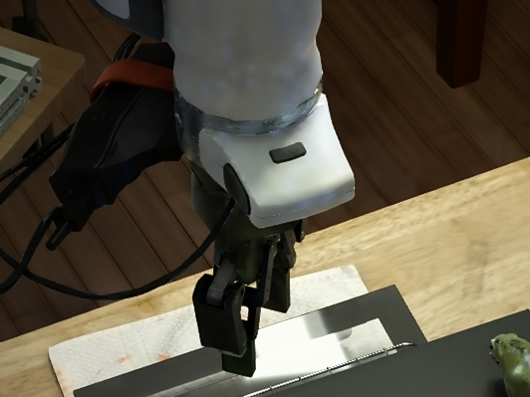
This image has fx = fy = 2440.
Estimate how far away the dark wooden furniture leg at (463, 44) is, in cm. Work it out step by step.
Real size ≈ 7.0 cm
Endpoints: (436, 43), (483, 45)
Size in the image = √((483 - 436)² + (45 - 43)²) = 47 px
Depth = focal length · real size / size in the image = 2440 · 7.0 / 47 = 363.4 cm
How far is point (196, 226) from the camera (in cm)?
342.4
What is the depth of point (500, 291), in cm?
205.2
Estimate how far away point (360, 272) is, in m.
2.067
